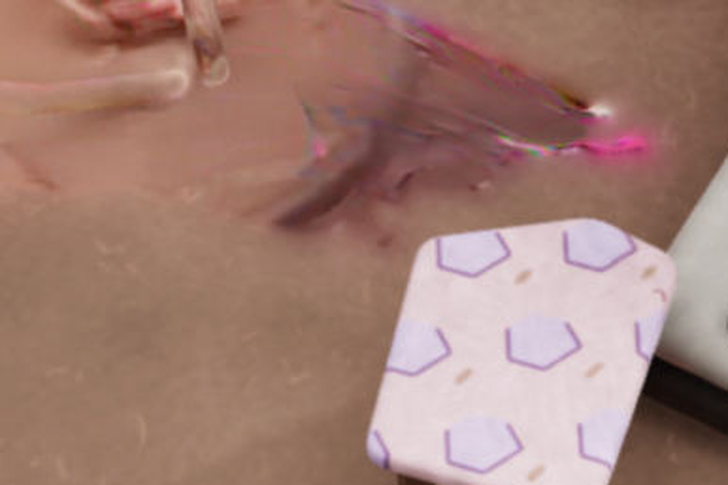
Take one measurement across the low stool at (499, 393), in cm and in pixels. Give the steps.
Real size ≈ 22.4 cm
Endpoints: (386, 362), (626, 429)
Size in pixels = sqrt((626 - 386)^2 + (429 - 362)^2) = 249 px
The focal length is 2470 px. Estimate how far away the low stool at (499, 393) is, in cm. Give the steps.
Distance from the camera = focal length * real size / size in pixels = 2470 * 22.4 / 249 = 222.2 cm
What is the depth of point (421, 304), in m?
2.25
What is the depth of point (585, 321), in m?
2.25
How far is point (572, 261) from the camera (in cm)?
228.3
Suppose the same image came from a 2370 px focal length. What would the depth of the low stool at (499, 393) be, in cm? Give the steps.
Distance from the camera = focal length * real size / size in pixels = 2370 * 22.4 / 249 = 213.2 cm
